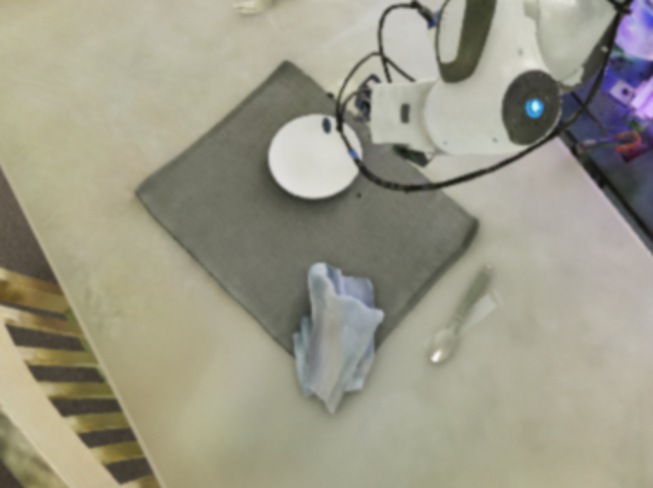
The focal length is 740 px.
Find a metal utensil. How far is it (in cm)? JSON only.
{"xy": [260, 2], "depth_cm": 124.2}
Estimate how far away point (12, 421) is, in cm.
87.8
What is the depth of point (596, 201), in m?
1.125
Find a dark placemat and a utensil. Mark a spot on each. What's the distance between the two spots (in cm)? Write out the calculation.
Dark placemat: pixel (231, 168), depth ≈ 113.3 cm
Utensil: pixel (446, 341), depth ≈ 104.4 cm
Difference in the image plane ≈ 40.7 cm
Depth difference = 113.3 - 104.4 = 8.9 cm
Straight-line distance = √(difference in the image plane² + depth difference²) = √(40.7² + 8.9²) = 41.7 cm
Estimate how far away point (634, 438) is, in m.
1.003
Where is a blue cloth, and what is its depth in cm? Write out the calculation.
Position in the image: (349, 352)
Edge pixels: (320, 399), (350, 276)
Size in the image = √((350 - 320)² + (399 - 276)²) = 127 px
True size ≈ 18.1 cm
Depth = focal length × true size / size in the image = 740 × 18.1 / 127 = 105.5 cm
